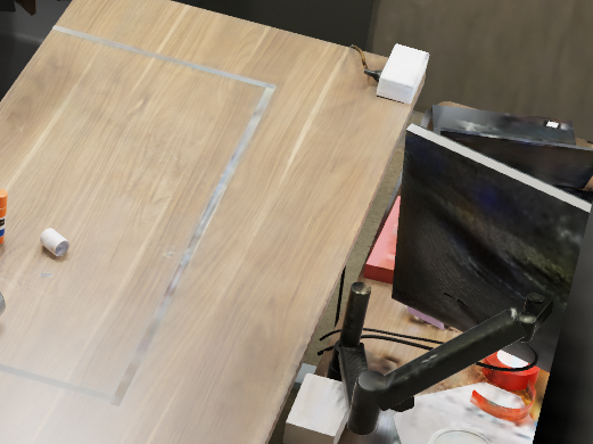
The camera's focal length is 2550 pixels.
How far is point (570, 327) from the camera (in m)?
3.54
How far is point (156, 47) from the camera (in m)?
5.10
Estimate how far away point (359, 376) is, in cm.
413.1
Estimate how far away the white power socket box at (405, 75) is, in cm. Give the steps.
True size ~ 7.7 cm
Endpoints: (384, 67), (420, 81)
Apparent size = sqrt((420 - 384)**2 + (81 - 67)**2) = 39 px
Depth = focal length * true size / apparent size = 2550 * 7.7 / 39 = 503.5 cm
